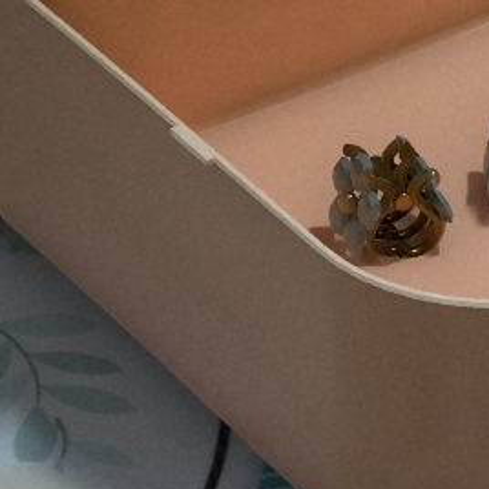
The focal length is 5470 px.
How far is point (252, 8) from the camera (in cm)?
86.8
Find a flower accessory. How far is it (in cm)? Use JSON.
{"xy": [371, 170], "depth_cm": 83.9}
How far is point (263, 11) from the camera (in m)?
0.870
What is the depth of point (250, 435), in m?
0.810
